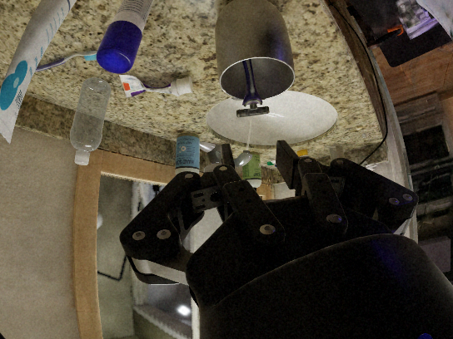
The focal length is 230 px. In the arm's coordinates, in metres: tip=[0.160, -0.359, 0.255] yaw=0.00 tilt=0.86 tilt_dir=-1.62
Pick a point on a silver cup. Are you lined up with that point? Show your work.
Silver cup: at (262, 35)
Where the gripper would land if lowered straight down: (239, 5)
Error right in the picture ≈ 0.017 m
Error up in the picture ≈ 0.015 m, after correcting for the viewing angle (in raw pixels, the point is below the landing spot)
Picture right, in the arm's axes = (cos(yaw), sin(yaw)) = (cos(0.00), sin(0.00)) = (1.000, 0.000)
Picture up, in the arm's axes = (-sin(yaw), cos(yaw)) = (0.000, 1.000)
Move = error right · picture right + error up · picture up = 0.017 · (1.000, 0.000) + 0.015 · (0.000, 1.000) = (0.017, 0.015) m
Target = tip + move = (0.160, -0.359) + (0.017, 0.015) = (0.177, -0.344) m
Length of the move = √(0.017² + 0.015²) = 0.023 m
Lined up (within 0.02 m)? 0.023 ≥ 0.02, so no
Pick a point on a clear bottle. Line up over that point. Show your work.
Clear bottle: at (88, 130)
Where the gripper would land if lowered straight down: (239, 5)
Error right in the picture ≈ -0.242 m
Error up in the picture ≈ -0.146 m
Picture right, in the arm's axes = (cos(yaw), sin(yaw)) = (cos(0.00), sin(0.00)) = (1.000, 0.000)
Picture up, in the arm's axes = (-sin(yaw), cos(yaw)) = (0.000, 1.000)
Move = error right · picture right + error up · picture up = -0.242 · (1.000, 0.000) + (-0.146) · (0.000, 1.000) = (-0.242, -0.146) m
Target = tip + move = (0.160, -0.359) + (-0.242, -0.146) = (-0.082, -0.505) m
Length of the move = √((-0.242)² + (-0.146)²) = 0.283 m
Lined up before the move (within 0.02 m)? 0.283 ≥ 0.02, so no
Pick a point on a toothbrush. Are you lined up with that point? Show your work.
Toothbrush: at (92, 53)
Where the gripper would land if lowered straight down: (239, 5)
Error right in the picture ≈ -0.222 m
Error up in the picture ≈ -0.071 m
Picture right, in the arm's axes = (cos(yaw), sin(yaw)) = (cos(0.00), sin(0.00)) = (1.000, 0.000)
Picture up, in the arm's axes = (-sin(yaw), cos(yaw)) = (0.000, 1.000)
Move = error right · picture right + error up · picture up = -0.222 · (1.000, 0.000) + (-0.071) · (0.000, 1.000) = (-0.222, -0.071) m
Target = tip + move = (0.160, -0.359) + (-0.222, -0.071) = (-0.062, -0.430) m
Length of the move = √((-0.222)² + (-0.071)²) = 0.233 m
Lined up (within 0.02 m)? 0.233 ≥ 0.02, so no
